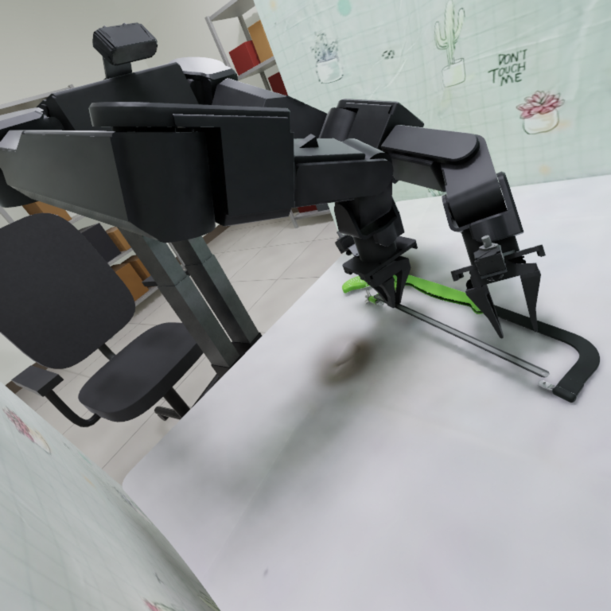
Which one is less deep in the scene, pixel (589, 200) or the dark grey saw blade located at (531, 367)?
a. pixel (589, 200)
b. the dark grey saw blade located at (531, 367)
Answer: b. the dark grey saw blade located at (531, 367)
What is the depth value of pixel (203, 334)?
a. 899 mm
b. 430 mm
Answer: a. 899 mm
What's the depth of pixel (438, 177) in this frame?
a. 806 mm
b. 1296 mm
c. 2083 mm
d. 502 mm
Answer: d. 502 mm
